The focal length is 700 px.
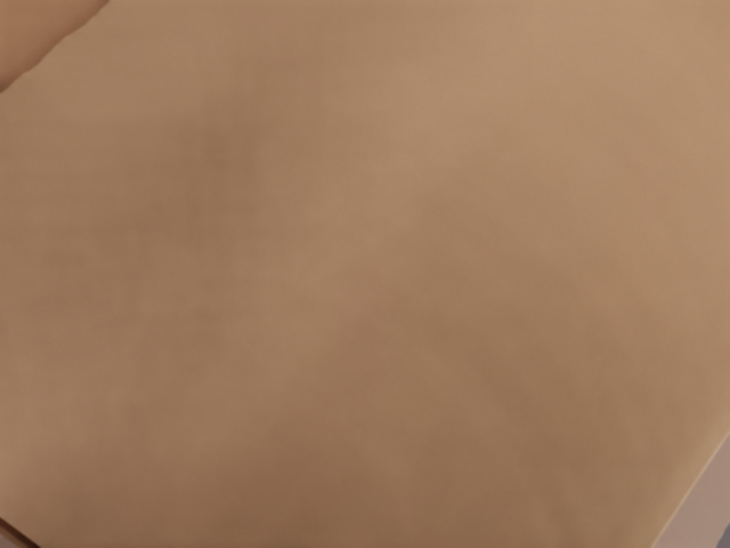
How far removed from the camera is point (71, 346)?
0.281 feet

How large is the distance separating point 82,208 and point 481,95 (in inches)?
2.35

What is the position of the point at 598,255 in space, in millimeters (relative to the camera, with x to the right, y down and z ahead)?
(38, -3, 115)

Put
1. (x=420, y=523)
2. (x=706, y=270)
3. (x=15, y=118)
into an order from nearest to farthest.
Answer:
(x=15, y=118) → (x=420, y=523) → (x=706, y=270)

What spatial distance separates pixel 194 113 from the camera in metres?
0.09

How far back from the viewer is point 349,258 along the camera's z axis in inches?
3.90

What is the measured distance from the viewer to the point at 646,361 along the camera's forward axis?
119mm

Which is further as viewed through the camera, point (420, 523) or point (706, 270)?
point (706, 270)

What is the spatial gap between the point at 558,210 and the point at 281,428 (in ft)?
0.18

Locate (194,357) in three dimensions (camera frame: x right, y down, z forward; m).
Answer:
(-0.022, 0.011, 0.091)

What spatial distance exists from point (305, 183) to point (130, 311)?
29mm

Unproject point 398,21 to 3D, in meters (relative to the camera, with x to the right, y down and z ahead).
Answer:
(0.005, -0.037, 0.102)

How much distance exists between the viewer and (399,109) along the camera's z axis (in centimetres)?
10.2

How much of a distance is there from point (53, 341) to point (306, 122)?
0.142 feet

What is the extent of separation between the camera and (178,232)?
90mm

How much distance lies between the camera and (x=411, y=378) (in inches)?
4.04

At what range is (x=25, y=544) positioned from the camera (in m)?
0.09

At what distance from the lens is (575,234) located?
0.11 m

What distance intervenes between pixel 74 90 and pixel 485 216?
60mm

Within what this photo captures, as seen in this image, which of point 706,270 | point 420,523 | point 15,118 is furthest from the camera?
point 706,270

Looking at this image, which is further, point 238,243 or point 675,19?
point 675,19
